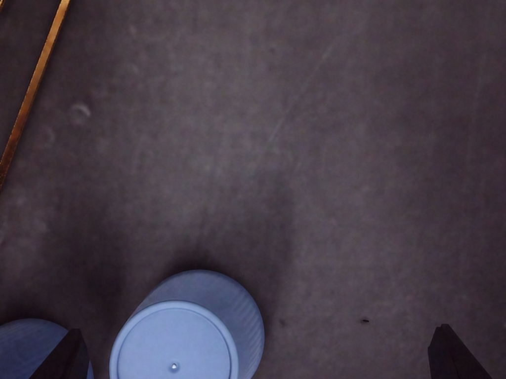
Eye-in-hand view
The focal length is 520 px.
how far sideways is the gold wire cup rack at x=19, y=122 from the tool tip
Report lengths in m. Just the number. Positive means right.
-0.16
How much further along its pointing direction must the tool tip go to reach the level of the gold wire cup rack at x=19, y=122? Report lengths in m. Just the number.
0.23
How far does pixel x=73, y=45 sit to either side of the jaws? Report lengths in m. Just the number. Positive means right.
-0.13
Which way must you shift to be aligned with pixel x=74, y=71: left or right?
left
pixel x=247, y=103 less than 0.57m from the end effector fingertips
Return a boolean.
True
How far to go forward till I'm level with pixel x=74, y=71? Report lengths in m. Just the number.
0.26
